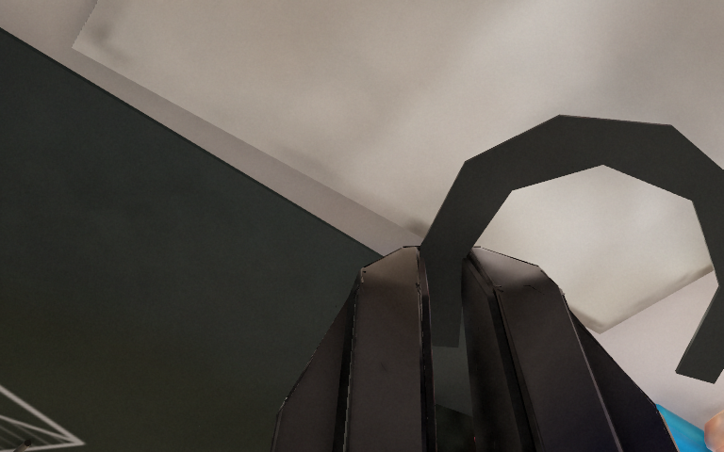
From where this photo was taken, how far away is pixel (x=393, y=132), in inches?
4.6 in

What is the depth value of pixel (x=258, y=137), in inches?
4.5 in

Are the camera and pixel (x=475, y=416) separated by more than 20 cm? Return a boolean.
false

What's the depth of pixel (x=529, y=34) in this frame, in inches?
4.1 in

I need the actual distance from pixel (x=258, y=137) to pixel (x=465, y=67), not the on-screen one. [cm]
3.7 cm

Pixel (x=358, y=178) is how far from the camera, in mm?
123 mm

